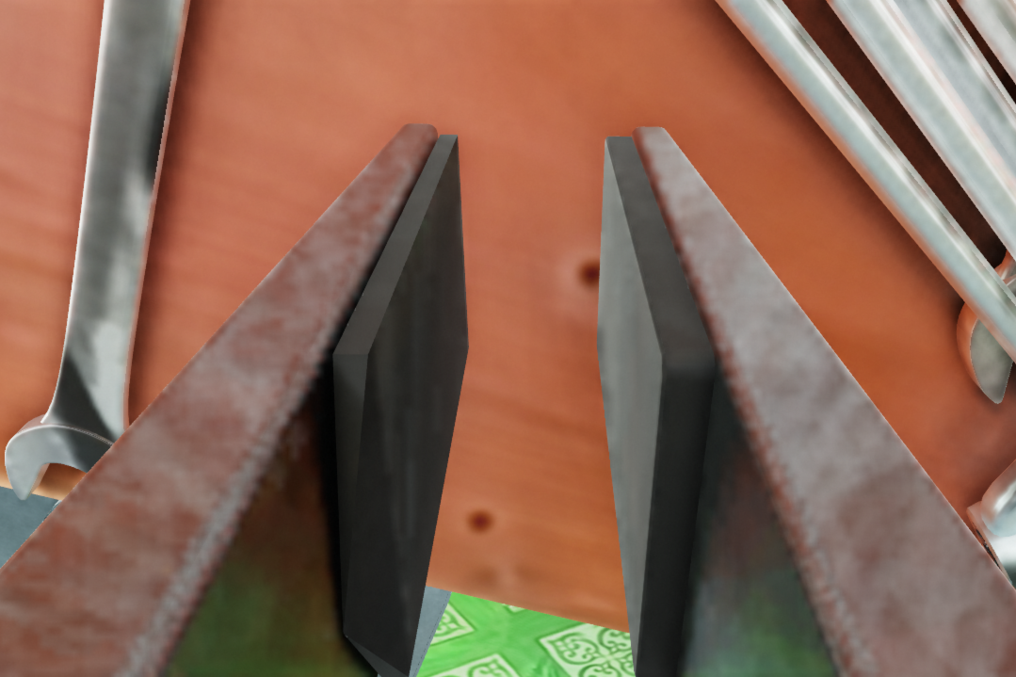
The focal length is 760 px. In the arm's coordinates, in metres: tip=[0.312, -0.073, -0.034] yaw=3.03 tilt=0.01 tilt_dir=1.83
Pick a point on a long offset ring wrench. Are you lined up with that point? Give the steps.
Long offset ring wrench: pixel (998, 508)
Spot straight below the gripper: (537, 160)
Gap right in the picture ≈ 0.090 m
Gap up in the picture ≈ -0.063 m
Picture right, in the arm's axes = (cos(yaw), sin(yaw)) = (cos(3.03), sin(3.03)) = (-0.994, 0.111)
Picture up, in the arm's axes = (-sin(yaw), cos(yaw)) = (-0.111, -0.994)
Move = gap right × picture right + gap up × picture up = 0.090 × (-0.994, 0.111) + (-0.063) × (-0.111, -0.994) = (-0.082, 0.073) m
New position = tip + move = (0.312, -0.073) + (-0.082, 0.073) = (0.230, 0.000) m
Length of the move = √((-0.082)² + 0.073²) = 0.110 m
Lined up (within 0.02 m)? 0.110 ≥ 0.02, so no
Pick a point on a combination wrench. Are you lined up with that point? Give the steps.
Combination wrench: pixel (55, 437)
Spot straight below the gripper: (537, 160)
Gap right in the picture ≈ -0.092 m
Gap up in the picture ≈ -0.053 m
Picture right, in the arm's axes = (cos(yaw), sin(yaw)) = (cos(3.03), sin(3.03)) = (-0.994, 0.111)
Picture up, in the arm's axes = (-sin(yaw), cos(yaw)) = (-0.111, -0.994)
Move = gap right × picture right + gap up × picture up = -0.092 × (-0.994, 0.111) + (-0.053) × (-0.111, -0.994) = (0.097, 0.042) m
New position = tip + move = (0.312, -0.073) + (0.097, 0.042) = (0.409, -0.031) m
Length of the move = √(0.097² + 0.042²) = 0.106 m
Lined up (within 0.02 m)? 0.106 ≥ 0.02, so no
